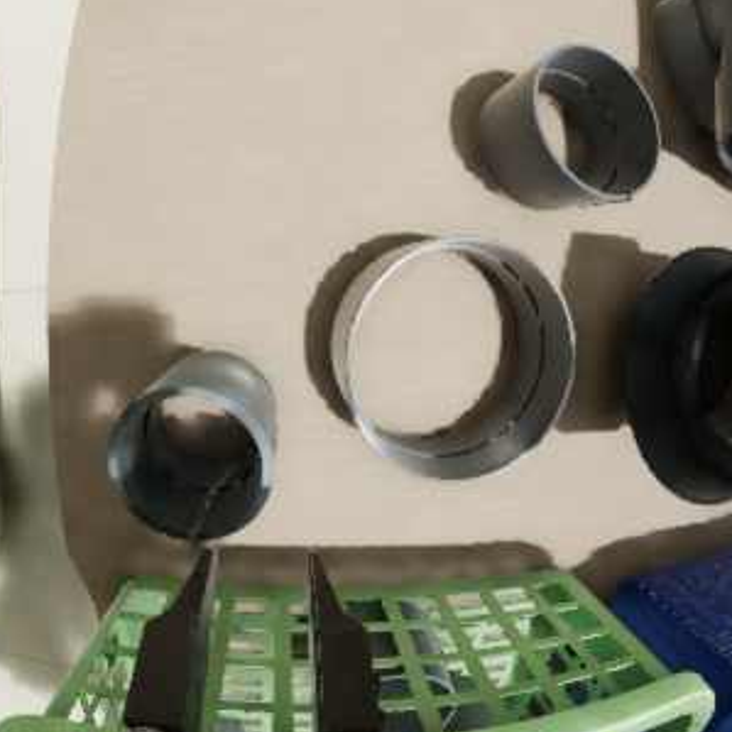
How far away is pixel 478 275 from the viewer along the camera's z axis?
0.235 m

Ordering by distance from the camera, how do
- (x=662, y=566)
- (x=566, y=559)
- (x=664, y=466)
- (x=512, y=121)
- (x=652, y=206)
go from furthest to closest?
1. (x=662, y=566)
2. (x=566, y=559)
3. (x=652, y=206)
4. (x=664, y=466)
5. (x=512, y=121)

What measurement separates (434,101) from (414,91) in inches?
0.43

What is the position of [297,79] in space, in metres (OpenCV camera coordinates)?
(-0.028, -0.138, 0.201)

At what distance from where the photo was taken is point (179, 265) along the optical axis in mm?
210

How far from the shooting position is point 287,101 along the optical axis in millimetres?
203

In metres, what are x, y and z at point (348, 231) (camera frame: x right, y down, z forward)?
(-0.007, -0.063, 0.220)

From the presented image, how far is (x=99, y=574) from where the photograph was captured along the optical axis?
234 millimetres

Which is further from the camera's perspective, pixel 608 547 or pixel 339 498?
pixel 608 547

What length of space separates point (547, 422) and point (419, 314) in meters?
0.080

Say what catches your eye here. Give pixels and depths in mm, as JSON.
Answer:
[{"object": "green plastic basket", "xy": [684, 720], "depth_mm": 158}, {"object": "pipe socket", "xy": [197, 510], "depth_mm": 175}, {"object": "pipe fitting", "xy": [711, 69], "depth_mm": 196}]

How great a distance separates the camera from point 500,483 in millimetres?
262

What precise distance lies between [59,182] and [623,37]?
335mm

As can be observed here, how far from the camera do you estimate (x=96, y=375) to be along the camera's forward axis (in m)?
0.212

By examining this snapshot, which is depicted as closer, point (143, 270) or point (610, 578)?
point (143, 270)

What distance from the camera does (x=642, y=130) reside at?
18.3cm

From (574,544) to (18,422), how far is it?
45.6 centimetres

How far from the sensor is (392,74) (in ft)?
0.683
